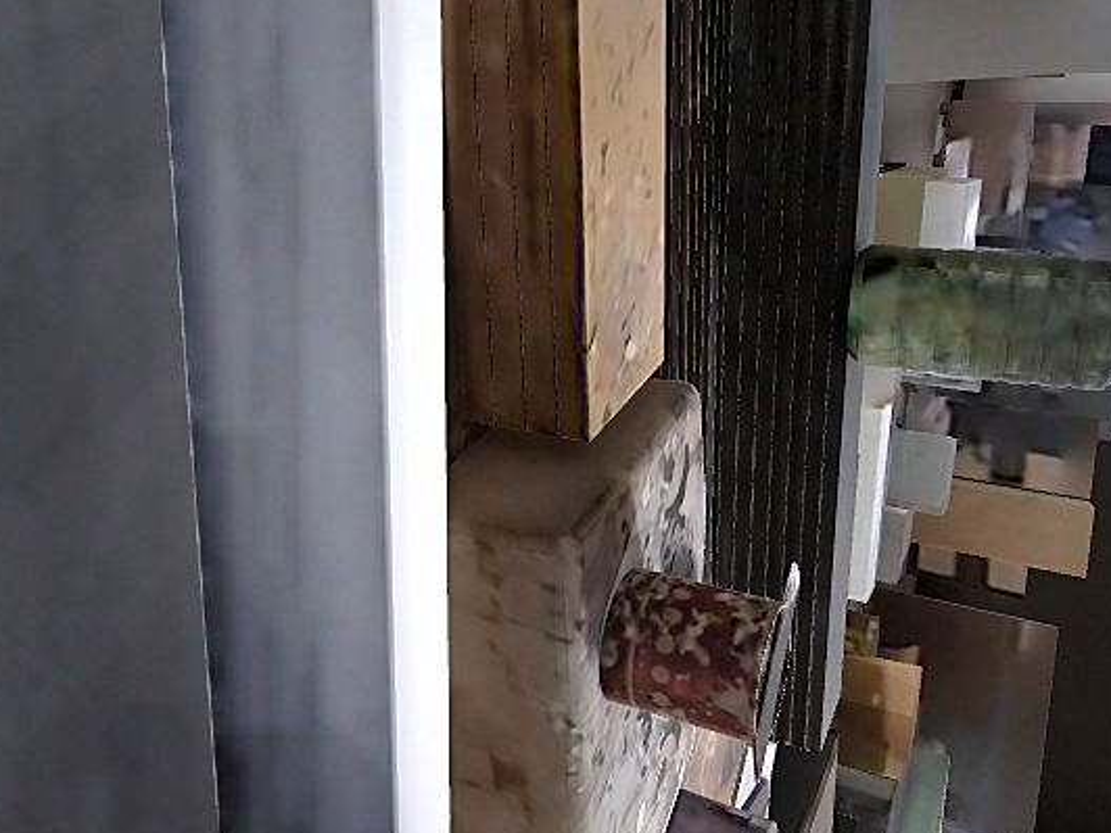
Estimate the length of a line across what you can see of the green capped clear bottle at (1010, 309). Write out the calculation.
Real span: about 7.8 cm
Edges: (1004, 381), (1015, 255)
Span in pixels = sqrt((1015 - 1004)^2 + (381 - 255)^2) = 126 px
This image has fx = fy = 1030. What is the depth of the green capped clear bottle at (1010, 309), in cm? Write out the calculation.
Distance from the camera = focal length * real span / span in pixels = 1030 * 7.8 / 126 = 63.8 cm
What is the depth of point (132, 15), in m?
0.156
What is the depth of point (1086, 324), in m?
0.594
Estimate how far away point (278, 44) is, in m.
0.067
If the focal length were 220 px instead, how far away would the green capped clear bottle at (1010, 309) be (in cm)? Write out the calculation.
Distance from the camera = focal length * real span / span in pixels = 220 * 7.8 / 126 = 13.6 cm
